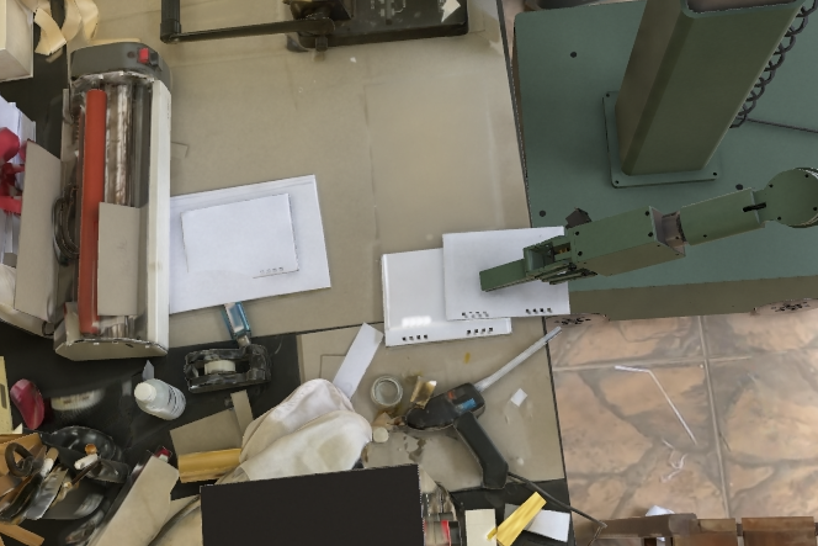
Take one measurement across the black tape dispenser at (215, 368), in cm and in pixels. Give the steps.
Physical size ≈ 10.4 cm
Endpoints: (185, 373), (268, 362)
Size in pixels = √((268 - 185)² + (373 - 362)²) = 84 px
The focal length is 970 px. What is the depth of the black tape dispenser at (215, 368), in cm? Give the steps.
Depth = focal length × physical size / size in pixels = 970 × 10.4 / 84 = 120.1 cm
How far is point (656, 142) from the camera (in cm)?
155.3
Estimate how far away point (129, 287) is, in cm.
119.5
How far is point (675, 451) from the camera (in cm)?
189.1
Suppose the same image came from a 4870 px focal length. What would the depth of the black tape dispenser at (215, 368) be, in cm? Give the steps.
Depth = focal length × physical size / size in pixels = 4870 × 10.4 / 84 = 603.0 cm
